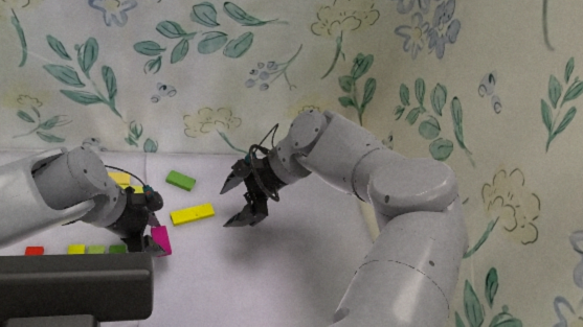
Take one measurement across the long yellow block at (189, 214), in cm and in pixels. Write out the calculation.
Real size ~ 9.2 cm
Edges: (171, 219), (213, 209)
Size in the image = sqrt((213 - 171)**2 + (219 - 209)**2) = 43 px
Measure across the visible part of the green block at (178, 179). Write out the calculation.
Real size ~ 6.2 cm
Edges: (168, 175), (193, 186)
Size in the image = sqrt((193 - 168)**2 + (186 - 175)**2) = 27 px
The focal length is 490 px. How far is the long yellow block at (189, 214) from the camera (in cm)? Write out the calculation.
Depth = focal length * real size / size in the image = 490 * 9.2 / 43 = 104.8 cm
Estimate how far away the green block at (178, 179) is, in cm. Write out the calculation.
Depth = focal length * real size / size in the image = 490 * 6.2 / 27 = 112.5 cm
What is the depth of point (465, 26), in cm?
79.9
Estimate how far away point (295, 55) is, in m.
1.000
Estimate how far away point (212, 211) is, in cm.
105.6
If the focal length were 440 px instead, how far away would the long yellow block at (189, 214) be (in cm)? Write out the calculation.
Depth = focal length * real size / size in the image = 440 * 9.2 / 43 = 94.1 cm
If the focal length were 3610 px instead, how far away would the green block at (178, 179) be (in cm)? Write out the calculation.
Depth = focal length * real size / size in the image = 3610 * 6.2 / 27 = 829.0 cm
